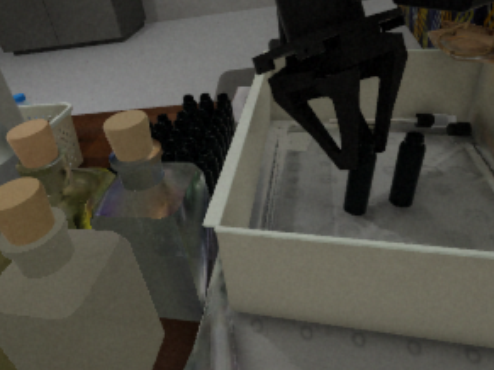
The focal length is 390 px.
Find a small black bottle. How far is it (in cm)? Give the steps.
Position in the image: (353, 190)
Edges: (353, 215), (367, 139)
Span in the image = √((367 - 353)² + (215 - 139)²) = 77 px
Physical span ≈ 6.4 cm
Distance = focal length × physical span / span in the image = 390 × 6.4 / 77 = 32.4 cm
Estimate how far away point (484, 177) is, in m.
0.35
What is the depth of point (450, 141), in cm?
41.2
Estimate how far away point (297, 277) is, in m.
0.21
